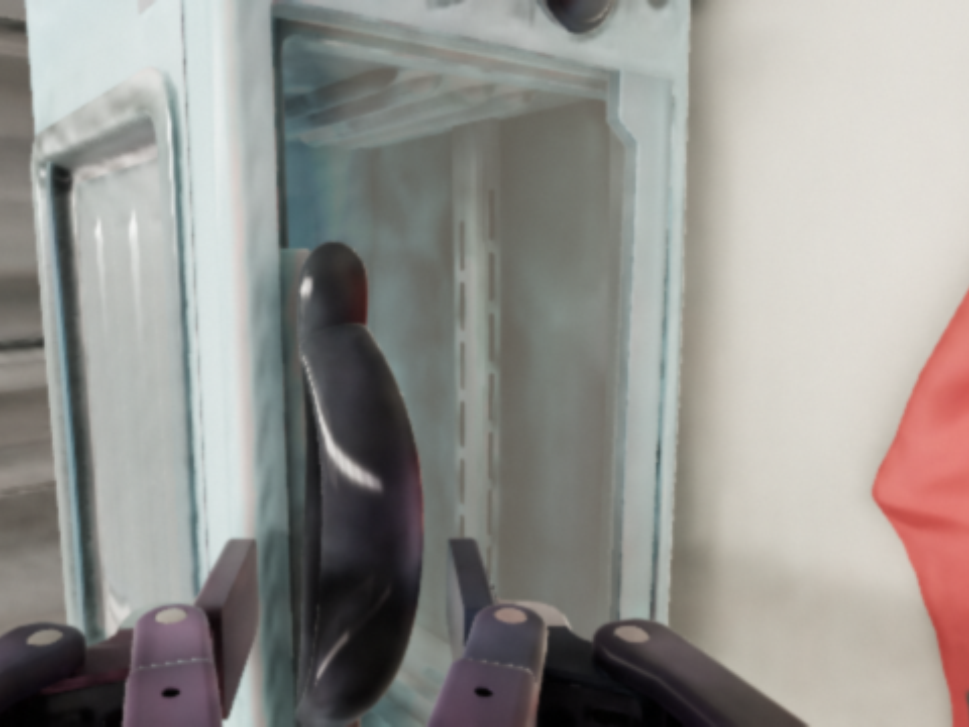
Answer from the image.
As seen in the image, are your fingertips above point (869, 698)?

Yes.

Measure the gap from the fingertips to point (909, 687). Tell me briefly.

Around 20.4 centimetres to point (909, 687).

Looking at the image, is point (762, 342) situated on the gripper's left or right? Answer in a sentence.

I'd say right.

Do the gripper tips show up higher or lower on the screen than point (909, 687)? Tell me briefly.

The gripper tips are higher in the photo.

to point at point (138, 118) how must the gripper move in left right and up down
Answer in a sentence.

It needs 6.0 centimetres to the left and 11.0 centimetres up.

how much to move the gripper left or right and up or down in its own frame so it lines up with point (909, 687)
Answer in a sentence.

In the gripper frame, pointing the fingers straight at point (909, 687) calls for a shift of 18.0 centimetres to the right and 6.8 centimetres down.

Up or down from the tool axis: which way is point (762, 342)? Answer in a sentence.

For pointing at point (762, 342), the required vertical shift in gripper coordinates is up.

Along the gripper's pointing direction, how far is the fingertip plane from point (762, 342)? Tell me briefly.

11.6 centimetres in the pointing direction.

